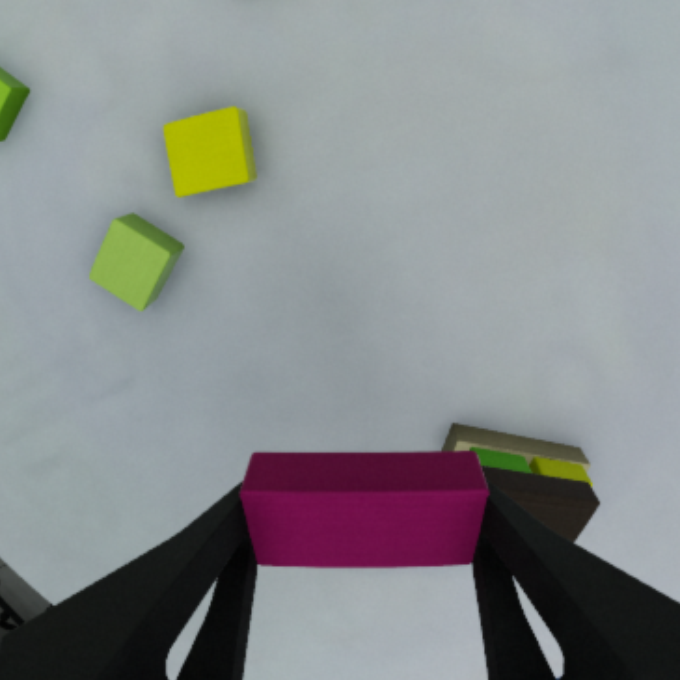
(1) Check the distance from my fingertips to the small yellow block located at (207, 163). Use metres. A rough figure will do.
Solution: I'd put it at 0.12 metres.
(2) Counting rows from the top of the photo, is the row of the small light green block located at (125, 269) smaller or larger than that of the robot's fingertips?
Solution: The row number is smaller for the small light green block located at (125, 269).
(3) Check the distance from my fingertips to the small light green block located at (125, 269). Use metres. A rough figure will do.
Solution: I'd put it at 0.12 metres.
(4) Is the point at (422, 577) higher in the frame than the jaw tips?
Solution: No.
